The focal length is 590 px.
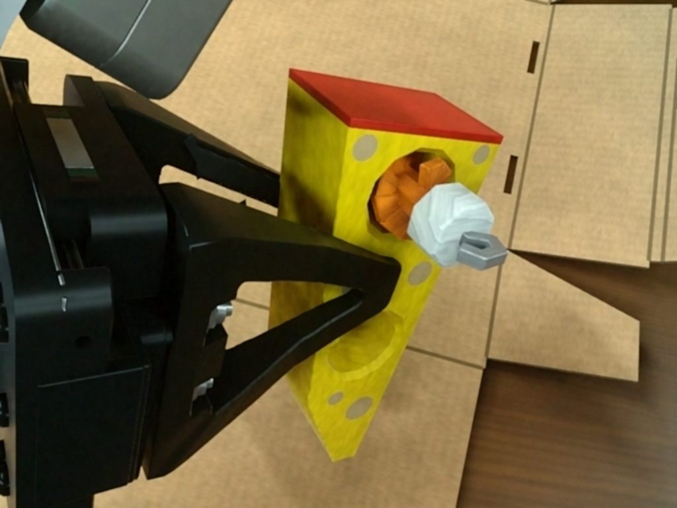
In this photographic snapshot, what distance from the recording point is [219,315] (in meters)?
0.123

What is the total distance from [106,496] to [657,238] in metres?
0.284

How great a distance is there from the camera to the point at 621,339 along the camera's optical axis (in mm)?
271

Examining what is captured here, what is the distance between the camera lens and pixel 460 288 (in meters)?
0.299

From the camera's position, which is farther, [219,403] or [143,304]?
[219,403]

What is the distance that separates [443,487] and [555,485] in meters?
0.054

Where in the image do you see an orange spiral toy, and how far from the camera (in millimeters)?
(403, 204), 156 millimeters

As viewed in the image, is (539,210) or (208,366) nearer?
(208,366)

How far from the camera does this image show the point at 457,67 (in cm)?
35.4

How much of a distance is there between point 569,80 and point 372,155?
25.1 cm

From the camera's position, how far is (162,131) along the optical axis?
0.150 metres

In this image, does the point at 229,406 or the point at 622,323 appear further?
the point at 622,323

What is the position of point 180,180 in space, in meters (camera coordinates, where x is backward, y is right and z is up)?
(-0.319, -0.085, 0.040)

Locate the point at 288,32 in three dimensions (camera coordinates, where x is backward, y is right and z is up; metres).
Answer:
(-0.360, -0.030, 0.134)

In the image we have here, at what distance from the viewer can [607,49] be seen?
0.349 m

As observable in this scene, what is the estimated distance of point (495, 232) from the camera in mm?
315

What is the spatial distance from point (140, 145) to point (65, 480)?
0.265ft

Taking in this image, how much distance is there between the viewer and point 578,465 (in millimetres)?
276
